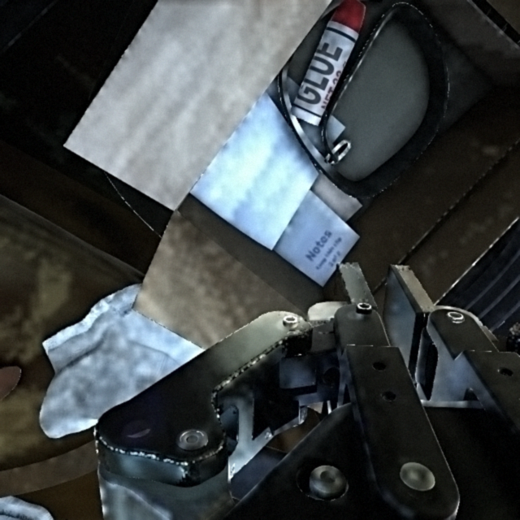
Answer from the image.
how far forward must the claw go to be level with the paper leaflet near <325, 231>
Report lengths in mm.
399mm
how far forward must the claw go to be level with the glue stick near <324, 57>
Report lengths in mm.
396mm
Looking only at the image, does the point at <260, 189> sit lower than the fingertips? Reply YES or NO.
NO
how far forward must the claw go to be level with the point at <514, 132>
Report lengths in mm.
328mm
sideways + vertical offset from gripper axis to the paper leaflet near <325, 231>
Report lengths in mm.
right 26mm; down 103mm
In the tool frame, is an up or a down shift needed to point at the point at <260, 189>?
down
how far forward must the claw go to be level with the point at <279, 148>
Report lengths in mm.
401mm
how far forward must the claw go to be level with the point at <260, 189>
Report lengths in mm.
386mm
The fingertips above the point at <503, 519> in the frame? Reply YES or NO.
YES
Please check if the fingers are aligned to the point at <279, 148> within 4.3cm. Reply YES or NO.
YES
